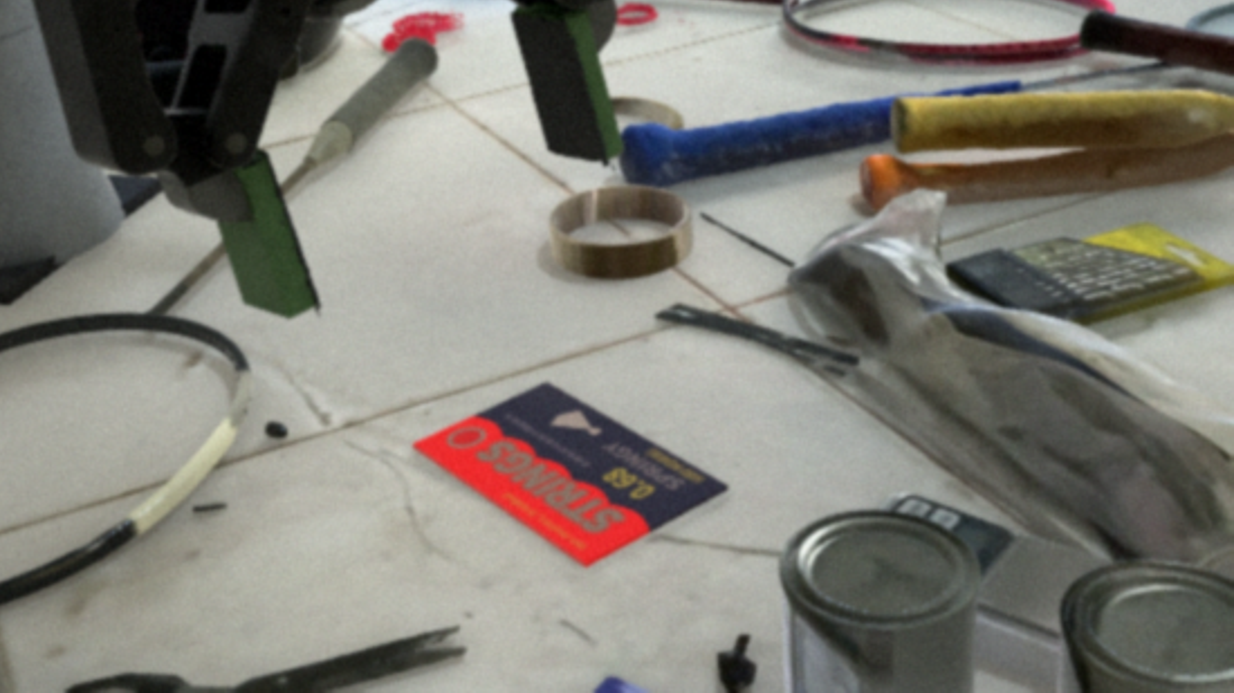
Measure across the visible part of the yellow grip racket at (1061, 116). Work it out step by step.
Actual size ≈ 3.2 cm
Opposite edges: (1061, 92), (1063, 147)
Size in the image = √((1063 - 1061)² + (147 - 92)²) = 55 px
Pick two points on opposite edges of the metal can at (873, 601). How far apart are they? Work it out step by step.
Actual size ≈ 6.3 cm
Opposite edges: (783, 601), (977, 601)
Size in the image = 977 - 783 = 194 px
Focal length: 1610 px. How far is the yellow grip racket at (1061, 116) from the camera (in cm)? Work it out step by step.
Distance = focal length · actual size / size in the image = 1610 · 3.2 / 55 = 93.7 cm
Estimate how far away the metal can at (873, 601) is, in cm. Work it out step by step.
Distance = focal length · actual size / size in the image = 1610 · 6.3 / 194 = 52.3 cm
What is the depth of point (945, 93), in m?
1.058
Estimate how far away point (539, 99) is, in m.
0.421
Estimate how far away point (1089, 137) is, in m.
0.938
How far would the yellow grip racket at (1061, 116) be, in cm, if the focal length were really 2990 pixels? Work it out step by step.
Distance = focal length · actual size / size in the image = 2990 · 3.2 / 55 = 174.0 cm
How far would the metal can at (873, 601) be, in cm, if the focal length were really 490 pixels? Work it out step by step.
Distance = focal length · actual size / size in the image = 490 · 6.3 / 194 = 15.9 cm
